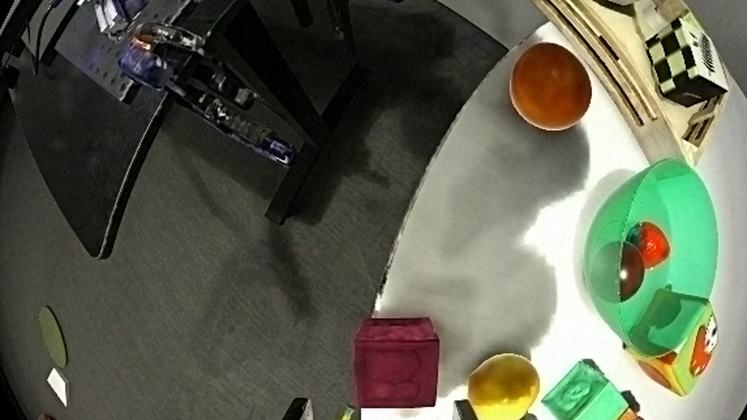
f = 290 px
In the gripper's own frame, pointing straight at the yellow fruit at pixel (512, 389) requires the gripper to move down.
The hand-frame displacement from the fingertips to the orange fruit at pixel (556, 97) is 122 mm right, 176 mm up and 48 mm forward.
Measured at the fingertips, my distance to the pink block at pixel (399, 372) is 59 mm.
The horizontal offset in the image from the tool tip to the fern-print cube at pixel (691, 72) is 325 mm right.
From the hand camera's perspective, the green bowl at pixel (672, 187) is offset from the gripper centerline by 116 mm up.
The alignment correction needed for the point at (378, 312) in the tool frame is 4 mm left and 20 mm up.
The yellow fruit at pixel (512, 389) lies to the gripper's right.
